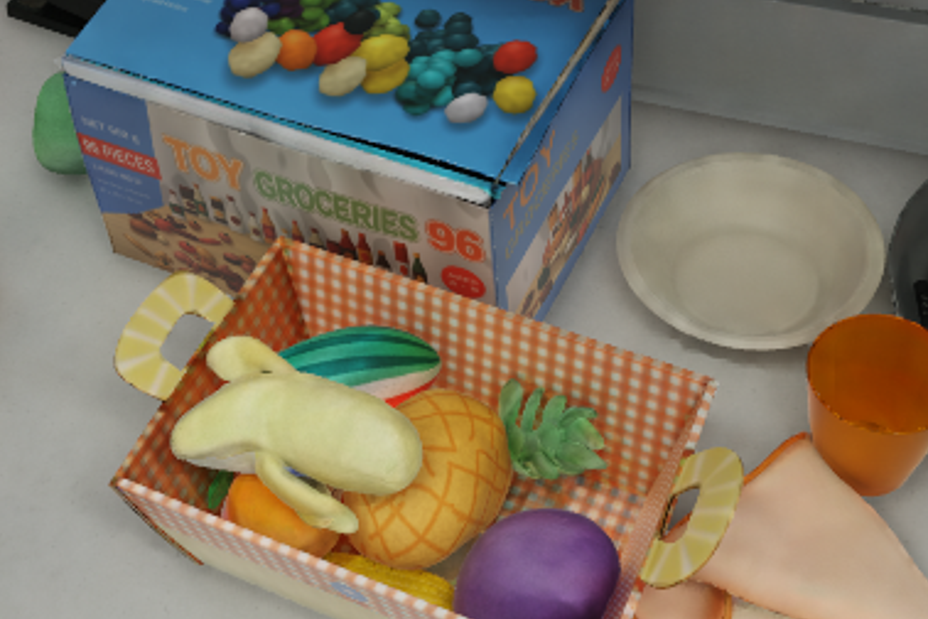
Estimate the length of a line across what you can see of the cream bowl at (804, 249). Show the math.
Actual span ≈ 15.9 cm
Edges: (616, 250), (883, 250)
Apparent span = 883 - 616 = 267 px
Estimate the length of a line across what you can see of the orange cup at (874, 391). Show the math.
Actual span ≈ 9.1 cm
Edges: (826, 464), (919, 324)
Apparent span = sqrt((919 - 826)^2 + (464 - 324)^2) = 168 px
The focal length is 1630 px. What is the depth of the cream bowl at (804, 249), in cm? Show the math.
Distance = focal length * actual span / apparent span = 1630 * 15.9 / 267 = 97.1 cm
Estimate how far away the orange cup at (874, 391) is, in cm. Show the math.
Distance = focal length * actual span / apparent span = 1630 * 9.1 / 168 = 88.3 cm
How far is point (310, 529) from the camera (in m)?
0.821
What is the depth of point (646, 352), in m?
0.986
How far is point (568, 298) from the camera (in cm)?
102.0
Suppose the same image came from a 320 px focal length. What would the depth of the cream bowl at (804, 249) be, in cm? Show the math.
Distance = focal length * actual span / apparent span = 320 * 15.9 / 267 = 19.1 cm
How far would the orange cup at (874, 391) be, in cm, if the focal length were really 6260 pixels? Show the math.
Distance = focal length * actual span / apparent span = 6260 * 9.1 / 168 = 339.1 cm
